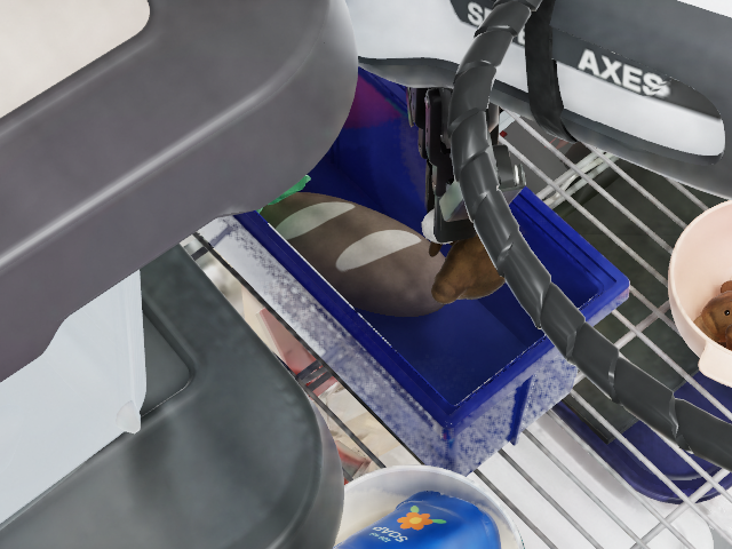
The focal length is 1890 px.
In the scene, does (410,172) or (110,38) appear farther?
(410,172)

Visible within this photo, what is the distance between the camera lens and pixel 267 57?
1.865 ft

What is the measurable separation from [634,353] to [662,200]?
164 millimetres

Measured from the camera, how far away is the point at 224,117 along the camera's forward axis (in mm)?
558

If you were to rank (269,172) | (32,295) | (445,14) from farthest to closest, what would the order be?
(445,14) → (269,172) → (32,295)

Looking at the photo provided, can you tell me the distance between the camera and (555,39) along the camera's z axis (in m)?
0.604

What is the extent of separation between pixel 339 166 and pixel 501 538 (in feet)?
0.948

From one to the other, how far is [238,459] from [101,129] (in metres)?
0.286

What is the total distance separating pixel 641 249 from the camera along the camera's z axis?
1.645m

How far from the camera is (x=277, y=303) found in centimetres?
116.7

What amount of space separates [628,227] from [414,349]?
0.539 m

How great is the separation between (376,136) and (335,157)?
75 millimetres

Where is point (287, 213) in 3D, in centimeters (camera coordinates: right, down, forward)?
(-4.9, -3.8, 116.9)

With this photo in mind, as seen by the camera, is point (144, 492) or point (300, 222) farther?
point (300, 222)

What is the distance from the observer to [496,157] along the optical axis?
0.887 m

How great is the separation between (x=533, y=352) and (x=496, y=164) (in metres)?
0.164

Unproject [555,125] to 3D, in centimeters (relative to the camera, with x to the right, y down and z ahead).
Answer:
(6.3, -4.9, 62.5)

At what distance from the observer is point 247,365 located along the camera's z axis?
83.5cm

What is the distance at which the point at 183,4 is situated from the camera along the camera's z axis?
57.9 cm

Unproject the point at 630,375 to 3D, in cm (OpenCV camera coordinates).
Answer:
(7.3, 2.8, 52.3)

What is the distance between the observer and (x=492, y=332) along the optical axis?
1.171m

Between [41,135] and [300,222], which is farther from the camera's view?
[300,222]

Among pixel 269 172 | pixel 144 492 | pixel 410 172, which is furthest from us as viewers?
pixel 410 172
